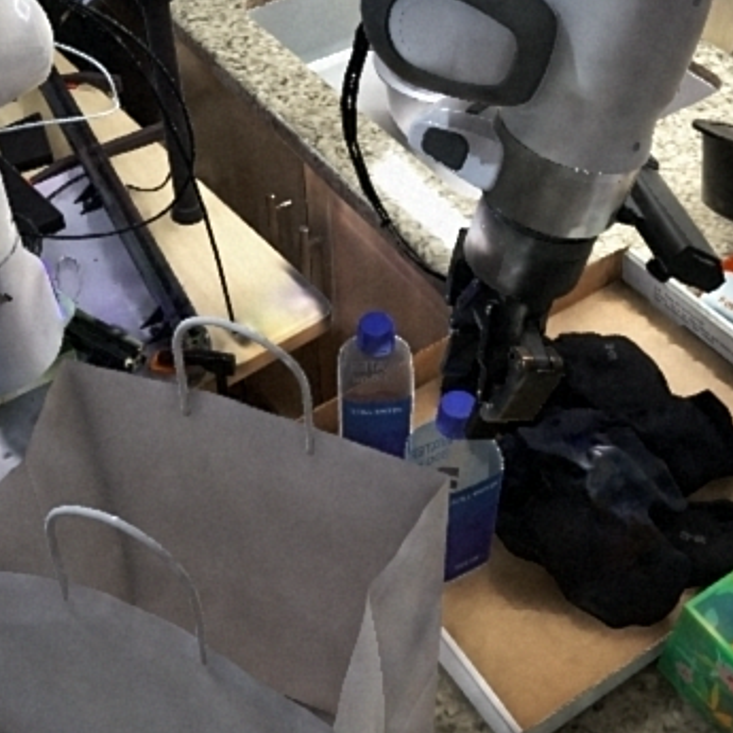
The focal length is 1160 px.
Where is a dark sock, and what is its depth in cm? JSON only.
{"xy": [623, 587], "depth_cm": 88.3}
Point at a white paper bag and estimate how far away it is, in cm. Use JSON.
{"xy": [103, 606], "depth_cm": 55.9}
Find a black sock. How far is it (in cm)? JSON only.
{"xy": [706, 438], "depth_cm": 96.3}
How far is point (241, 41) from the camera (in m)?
1.556
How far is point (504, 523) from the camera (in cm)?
92.5
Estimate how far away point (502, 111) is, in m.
0.657
